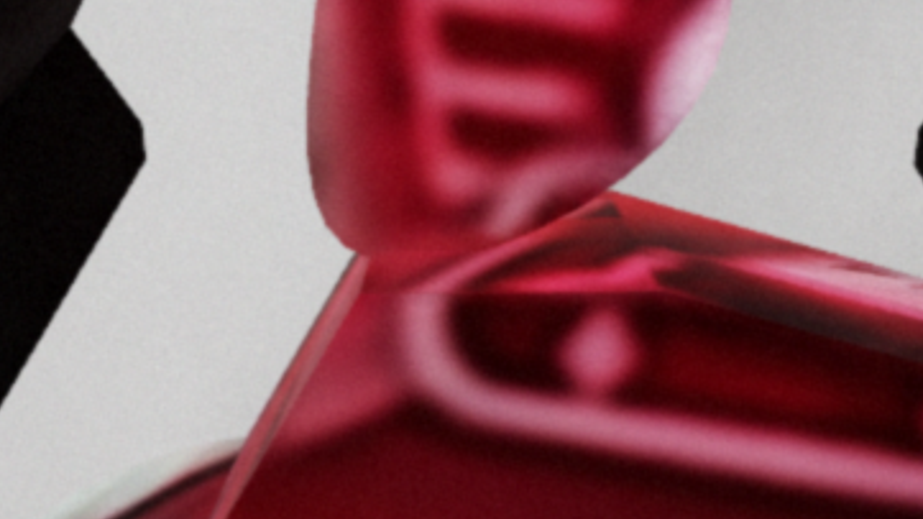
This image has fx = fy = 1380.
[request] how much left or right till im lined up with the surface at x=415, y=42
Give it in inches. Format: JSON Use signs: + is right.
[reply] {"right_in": -0.4}
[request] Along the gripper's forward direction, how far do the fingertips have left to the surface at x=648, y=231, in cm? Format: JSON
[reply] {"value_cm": 2.2}
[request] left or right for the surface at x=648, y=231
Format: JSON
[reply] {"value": "right"}
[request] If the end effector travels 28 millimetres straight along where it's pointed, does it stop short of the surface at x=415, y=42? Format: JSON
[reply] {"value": false}
